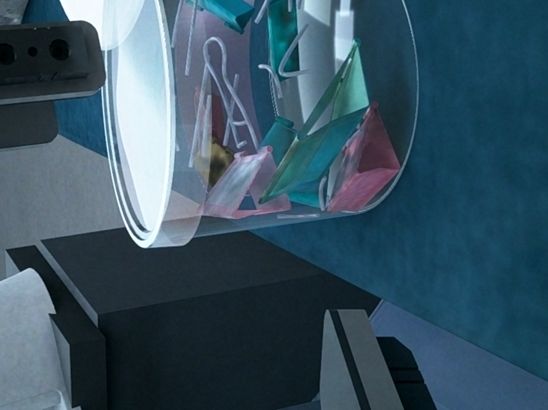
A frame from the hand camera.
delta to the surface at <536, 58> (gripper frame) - Right by 10.9 centimetres, then up by 3.3 centimetres, then forward by 8.3 centimetres
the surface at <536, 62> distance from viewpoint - 26.7 centimetres
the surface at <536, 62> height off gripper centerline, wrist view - Up by 3.2 centimetres
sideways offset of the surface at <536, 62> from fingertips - Right by 10.9 centimetres
